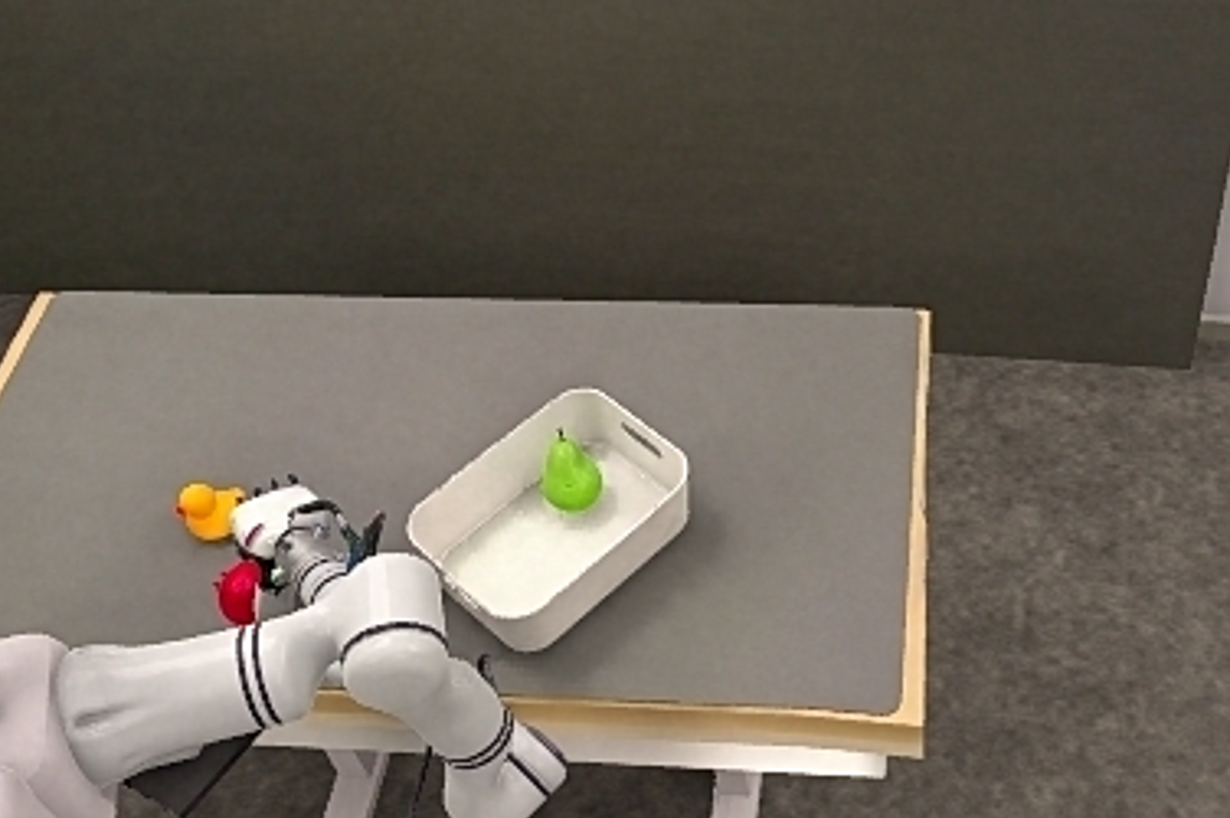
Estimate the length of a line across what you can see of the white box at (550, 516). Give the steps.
Actual size ≈ 29.7 cm
Endpoints: (457, 598), (652, 428)
Size in the image = √((652 - 457)² + (598 - 428)²) = 259 px
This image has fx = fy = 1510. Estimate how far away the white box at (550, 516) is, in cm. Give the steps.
Depth = focal length × actual size / size in the image = 1510 × 29.7 / 259 = 173.2 cm
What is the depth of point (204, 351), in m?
2.02
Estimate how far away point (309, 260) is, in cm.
303.2
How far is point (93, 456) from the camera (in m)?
1.91
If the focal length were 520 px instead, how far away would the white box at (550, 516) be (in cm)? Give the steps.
Depth = focal length × actual size / size in the image = 520 × 29.7 / 259 = 59.6 cm
